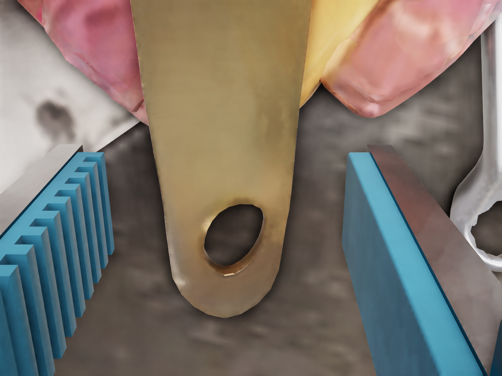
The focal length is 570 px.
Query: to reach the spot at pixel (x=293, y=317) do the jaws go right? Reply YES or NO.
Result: YES
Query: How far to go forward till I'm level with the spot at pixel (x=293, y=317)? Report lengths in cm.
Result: 1.5
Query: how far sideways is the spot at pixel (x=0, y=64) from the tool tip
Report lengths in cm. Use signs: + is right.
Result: -4.0
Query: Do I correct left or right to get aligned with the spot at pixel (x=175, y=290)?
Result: left
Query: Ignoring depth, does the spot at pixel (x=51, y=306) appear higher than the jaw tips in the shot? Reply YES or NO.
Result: NO
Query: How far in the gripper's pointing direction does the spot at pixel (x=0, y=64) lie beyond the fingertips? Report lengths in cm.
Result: 2.0
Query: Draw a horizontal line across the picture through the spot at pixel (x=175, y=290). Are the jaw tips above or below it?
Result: above
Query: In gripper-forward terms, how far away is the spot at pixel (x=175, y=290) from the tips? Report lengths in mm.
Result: 17
